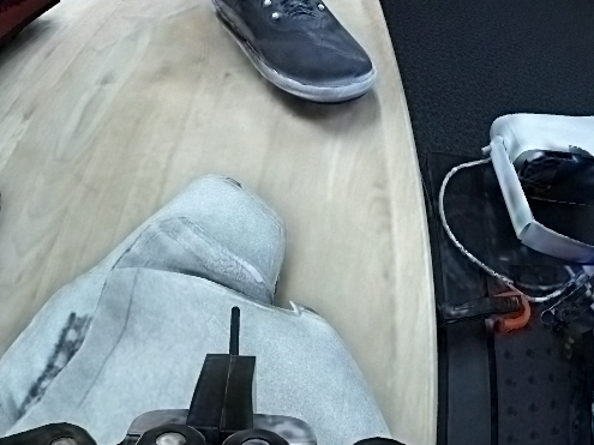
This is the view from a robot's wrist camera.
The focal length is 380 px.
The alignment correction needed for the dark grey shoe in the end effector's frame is 0.028 m right and 0.187 m up.
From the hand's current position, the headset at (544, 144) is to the right.
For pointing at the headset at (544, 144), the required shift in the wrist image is up.
